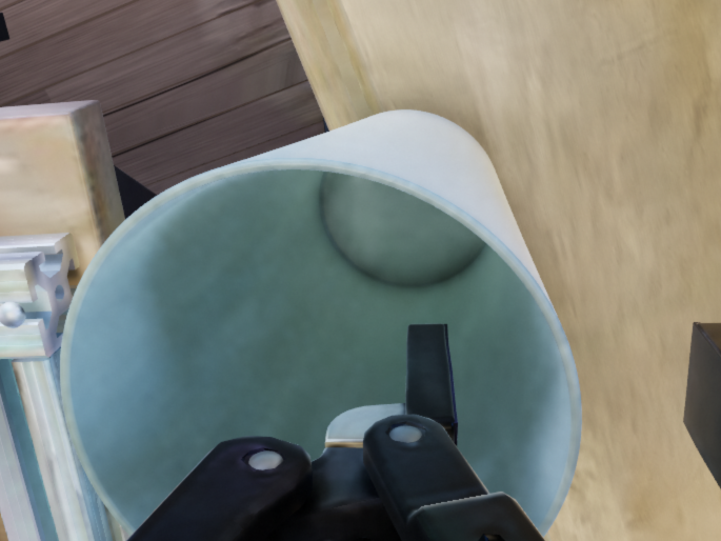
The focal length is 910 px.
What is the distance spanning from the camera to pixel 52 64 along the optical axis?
1244mm

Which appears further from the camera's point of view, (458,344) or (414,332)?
(458,344)

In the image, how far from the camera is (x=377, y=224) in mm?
274

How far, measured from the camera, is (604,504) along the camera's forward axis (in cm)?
29.9

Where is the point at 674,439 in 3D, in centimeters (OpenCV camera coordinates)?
(10.0, 5.4, 28.6)

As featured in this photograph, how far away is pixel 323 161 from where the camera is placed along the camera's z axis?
0.138m

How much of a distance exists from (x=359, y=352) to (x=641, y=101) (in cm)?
10.5

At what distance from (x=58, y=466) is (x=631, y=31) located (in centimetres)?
26.8

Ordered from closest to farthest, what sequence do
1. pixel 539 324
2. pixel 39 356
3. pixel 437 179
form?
pixel 437 179 → pixel 539 324 → pixel 39 356

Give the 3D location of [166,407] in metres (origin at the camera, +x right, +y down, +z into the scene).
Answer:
(-0.040, 0.028, 0.189)

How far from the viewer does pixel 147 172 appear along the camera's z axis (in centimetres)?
127.6

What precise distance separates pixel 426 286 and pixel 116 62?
3.444 ft

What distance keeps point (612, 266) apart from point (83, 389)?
16.4 centimetres

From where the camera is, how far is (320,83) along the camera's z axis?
26.9 centimetres

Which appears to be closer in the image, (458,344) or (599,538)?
(458,344)

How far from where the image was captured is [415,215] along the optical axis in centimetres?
27.1

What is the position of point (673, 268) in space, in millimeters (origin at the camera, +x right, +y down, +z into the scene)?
(93, 0, 266)

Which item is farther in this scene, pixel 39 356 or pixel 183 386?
pixel 39 356

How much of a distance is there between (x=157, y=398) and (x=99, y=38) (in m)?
1.127

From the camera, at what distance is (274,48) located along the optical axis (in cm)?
118.3

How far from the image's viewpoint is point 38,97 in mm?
1264

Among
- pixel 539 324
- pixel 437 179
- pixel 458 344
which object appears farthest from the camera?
pixel 458 344

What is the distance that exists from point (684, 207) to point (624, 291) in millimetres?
31
